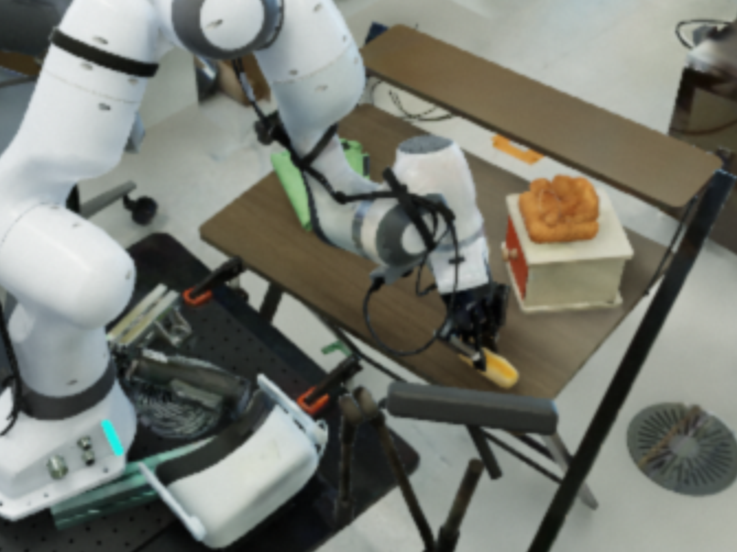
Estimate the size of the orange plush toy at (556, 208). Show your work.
Real size: about 11.1 cm
Endpoints: (519, 211), (598, 205)
Size in pixels = sqrt((598 - 519)^2 + (211 - 205)^2) = 79 px
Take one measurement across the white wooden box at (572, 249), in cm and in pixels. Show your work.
Real size: about 18.1 cm
Endpoints: (501, 256), (629, 245)
Size in pixels = sqrt((629 - 501)^2 + (256 - 245)^2) = 128 px
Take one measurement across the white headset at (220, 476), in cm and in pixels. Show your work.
Real size: about 19.7 cm
Endpoints: (173, 512), (305, 413)
Size in pixels = sqrt((305 - 173)^2 + (512 - 413)^2) = 165 px
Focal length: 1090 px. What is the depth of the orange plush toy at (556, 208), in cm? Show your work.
Distance = focal length * real size / size in pixels = 1090 * 11.1 / 79 = 153.2 cm
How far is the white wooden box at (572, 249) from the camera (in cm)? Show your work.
Distance = focal length * real size / size in pixels = 1090 * 18.1 / 128 = 154.1 cm
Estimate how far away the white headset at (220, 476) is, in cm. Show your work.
Distance = focal length * real size / size in pixels = 1090 * 19.7 / 165 = 130.1 cm
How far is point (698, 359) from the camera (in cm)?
240.9
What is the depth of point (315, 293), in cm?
168.4
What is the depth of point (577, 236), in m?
1.564
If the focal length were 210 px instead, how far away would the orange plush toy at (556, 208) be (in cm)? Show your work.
Distance = focal length * real size / size in pixels = 210 * 11.1 / 79 = 29.5 cm
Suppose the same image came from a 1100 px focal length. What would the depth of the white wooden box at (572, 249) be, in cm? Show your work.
Distance = focal length * real size / size in pixels = 1100 * 18.1 / 128 = 155.5 cm
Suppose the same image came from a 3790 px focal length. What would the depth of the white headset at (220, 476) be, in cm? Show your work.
Distance = focal length * real size / size in pixels = 3790 * 19.7 / 165 = 452.5 cm
